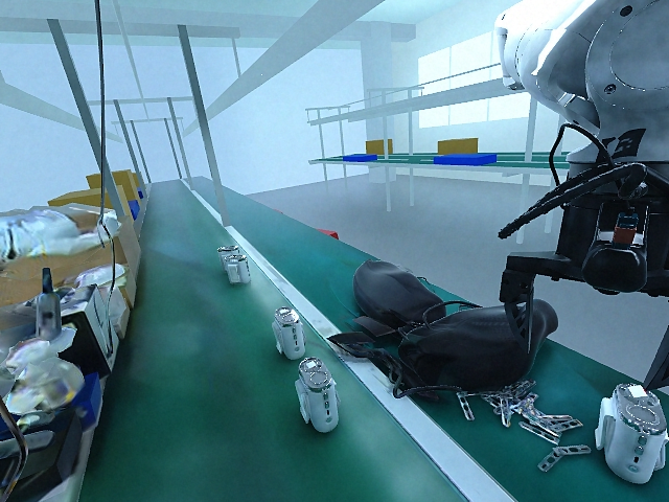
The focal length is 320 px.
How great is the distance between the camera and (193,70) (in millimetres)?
1406

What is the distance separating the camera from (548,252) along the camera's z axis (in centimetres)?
30.5

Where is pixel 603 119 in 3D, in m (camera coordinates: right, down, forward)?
(0.192, -0.094, 0.225)

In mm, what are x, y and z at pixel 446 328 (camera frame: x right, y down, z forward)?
(188, 130, 526)

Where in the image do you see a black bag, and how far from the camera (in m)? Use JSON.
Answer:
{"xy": [493, 355], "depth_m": 0.461}

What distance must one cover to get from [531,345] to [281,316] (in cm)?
42.0

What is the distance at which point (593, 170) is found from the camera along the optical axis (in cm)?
22.7

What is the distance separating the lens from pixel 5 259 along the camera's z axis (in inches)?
28.44

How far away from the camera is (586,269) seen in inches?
8.78

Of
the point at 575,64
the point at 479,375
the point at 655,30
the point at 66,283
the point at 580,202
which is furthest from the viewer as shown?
the point at 66,283

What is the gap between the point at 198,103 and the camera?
1.445 meters

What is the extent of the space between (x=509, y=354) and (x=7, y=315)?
848mm

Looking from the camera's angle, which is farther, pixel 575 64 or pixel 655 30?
pixel 575 64

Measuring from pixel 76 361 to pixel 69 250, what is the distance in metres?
0.348

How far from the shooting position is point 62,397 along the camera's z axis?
0.446m

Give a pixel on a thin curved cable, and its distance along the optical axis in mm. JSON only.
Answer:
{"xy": [18, 436], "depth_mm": 300}

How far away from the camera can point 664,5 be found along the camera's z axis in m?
0.189

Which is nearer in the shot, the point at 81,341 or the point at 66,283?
the point at 81,341

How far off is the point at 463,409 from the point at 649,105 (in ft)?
1.338
